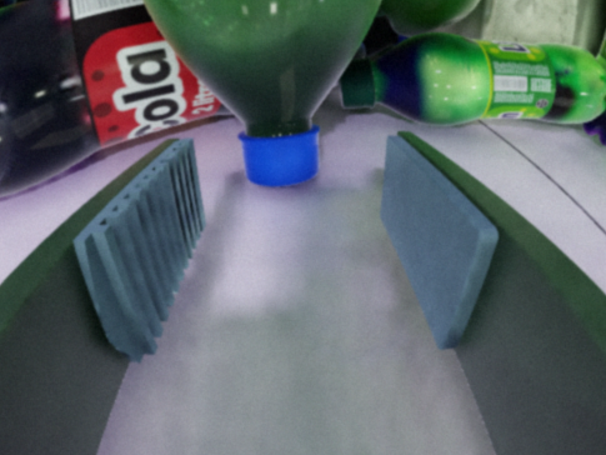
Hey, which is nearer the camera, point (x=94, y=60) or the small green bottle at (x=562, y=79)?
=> Point (x=94, y=60)
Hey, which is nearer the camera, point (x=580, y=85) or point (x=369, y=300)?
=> Point (x=369, y=300)
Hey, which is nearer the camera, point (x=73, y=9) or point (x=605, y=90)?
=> Point (x=73, y=9)
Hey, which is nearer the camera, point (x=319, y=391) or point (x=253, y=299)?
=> Point (x=319, y=391)
